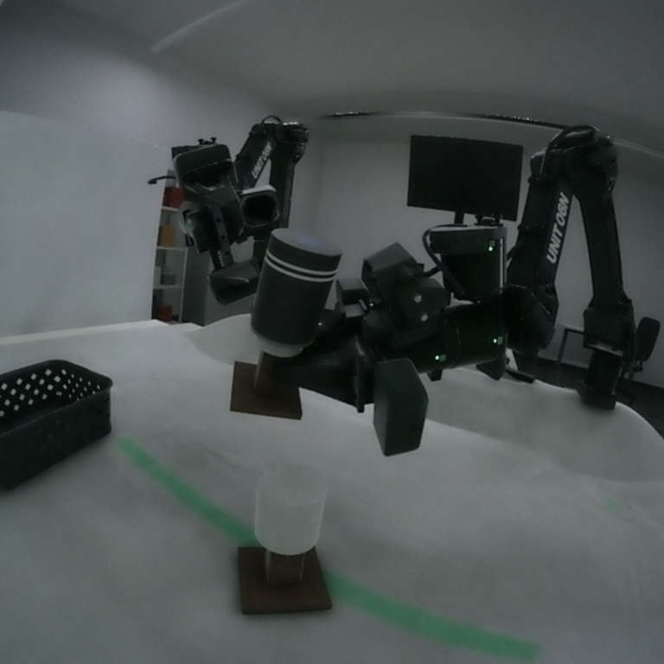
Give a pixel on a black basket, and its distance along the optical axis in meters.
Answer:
[21, 440], 0.257 meters

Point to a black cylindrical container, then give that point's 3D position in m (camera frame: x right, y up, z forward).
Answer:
(297, 319), at (-0.023, 0.009, 0.235)

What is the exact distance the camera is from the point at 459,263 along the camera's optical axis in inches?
10.34

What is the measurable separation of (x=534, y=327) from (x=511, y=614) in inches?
9.77

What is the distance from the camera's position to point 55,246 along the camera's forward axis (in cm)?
61.9

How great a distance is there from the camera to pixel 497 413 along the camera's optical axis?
49.3 centimetres

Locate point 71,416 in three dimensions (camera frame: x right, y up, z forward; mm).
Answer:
(-261, -85, 270)

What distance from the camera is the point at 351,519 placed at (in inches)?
11.15

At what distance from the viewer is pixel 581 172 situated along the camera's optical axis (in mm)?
284

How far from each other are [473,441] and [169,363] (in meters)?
0.55

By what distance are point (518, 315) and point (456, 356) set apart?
0.08 metres

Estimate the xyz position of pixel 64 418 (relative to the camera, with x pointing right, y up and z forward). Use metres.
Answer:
(-0.263, -0.085, 0.261)

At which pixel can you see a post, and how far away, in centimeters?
(291,573), 18.7 centimeters

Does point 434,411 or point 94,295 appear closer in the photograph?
point 434,411

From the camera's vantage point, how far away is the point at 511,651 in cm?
13.8

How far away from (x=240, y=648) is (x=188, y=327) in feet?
2.82

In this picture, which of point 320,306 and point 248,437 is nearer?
point 320,306

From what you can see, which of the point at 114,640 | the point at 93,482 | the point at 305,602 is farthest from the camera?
the point at 93,482

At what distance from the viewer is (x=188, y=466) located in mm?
318

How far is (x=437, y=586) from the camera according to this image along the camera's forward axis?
0.21 m
